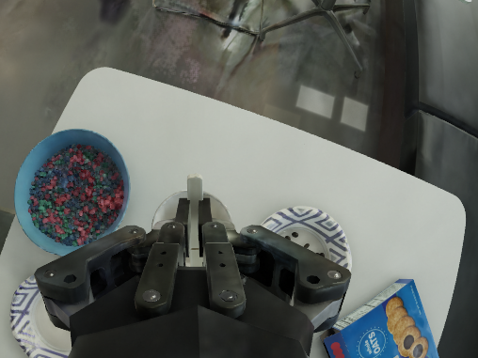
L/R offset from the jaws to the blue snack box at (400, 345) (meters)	0.299 right
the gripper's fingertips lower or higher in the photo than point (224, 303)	higher
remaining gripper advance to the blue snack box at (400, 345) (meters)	0.070
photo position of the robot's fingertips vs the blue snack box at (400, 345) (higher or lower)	higher
